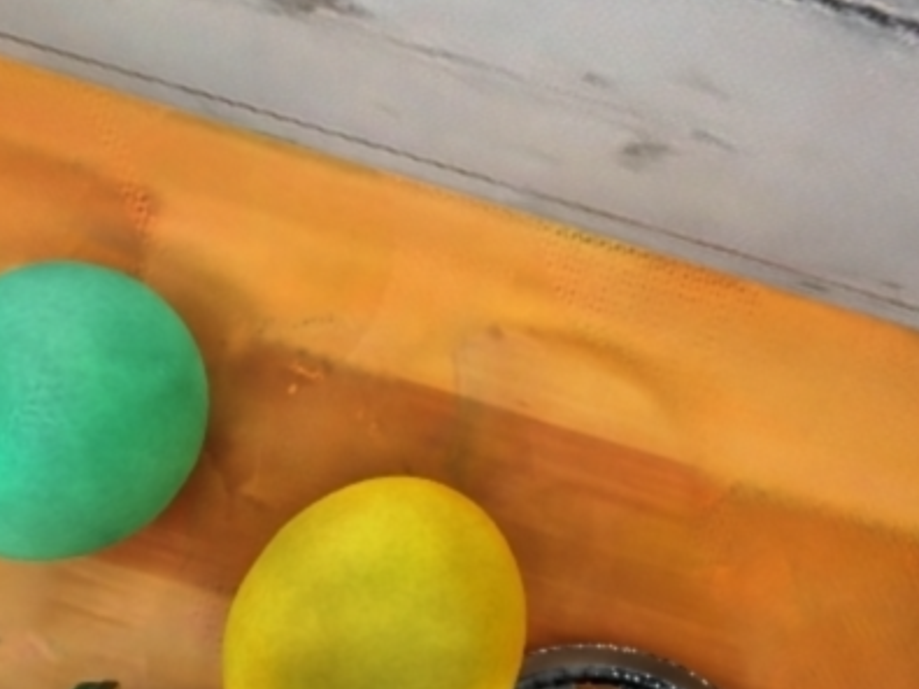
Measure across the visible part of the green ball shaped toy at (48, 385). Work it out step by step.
Actual size: about 6.0 cm
Edge pixels: (48, 260), (48, 560)
Apparent size = 560 - 260 = 300 px
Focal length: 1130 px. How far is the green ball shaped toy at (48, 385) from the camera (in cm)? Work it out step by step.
Distance = focal length * actual size / apparent size = 1130 * 6.0 / 300 = 22.6 cm
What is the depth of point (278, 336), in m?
0.274
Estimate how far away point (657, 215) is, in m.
0.263
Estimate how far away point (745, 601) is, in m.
0.269
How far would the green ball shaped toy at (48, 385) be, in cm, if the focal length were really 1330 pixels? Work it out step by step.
Distance = focal length * actual size / apparent size = 1330 * 6.0 / 300 = 26.6 cm
